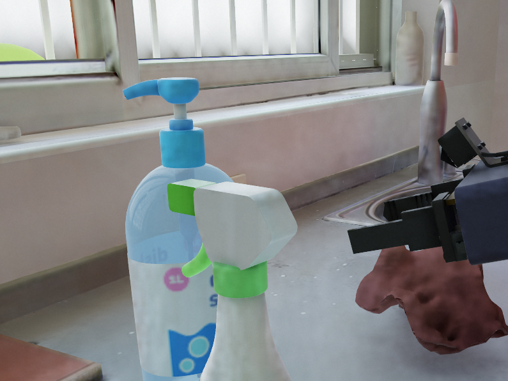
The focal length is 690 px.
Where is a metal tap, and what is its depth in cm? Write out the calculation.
Position in the image: (427, 153)
Opposite edges: (430, 184), (434, 79)
Apparent span = sqrt((434 - 430)^2 + (184 - 79)^2) = 105 px
Real span: about 21.8 cm
Depth = focal length * real span / apparent span = 690 * 21.8 / 105 = 143.3 cm
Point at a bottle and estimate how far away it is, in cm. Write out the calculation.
Position in the image: (414, 46)
Opposite edges: (409, 19), (409, 85)
Apparent span = 85 - 19 = 66 px
Real span: about 16.5 cm
Depth = focal length * real span / apparent span = 690 * 16.5 / 66 = 172.5 cm
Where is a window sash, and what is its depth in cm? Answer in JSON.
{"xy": [214, 76], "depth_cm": 122.8}
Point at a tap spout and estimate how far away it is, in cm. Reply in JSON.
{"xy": [446, 15], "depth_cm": 127.5}
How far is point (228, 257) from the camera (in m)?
0.41
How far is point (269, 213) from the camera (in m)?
0.39
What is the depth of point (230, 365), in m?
0.43
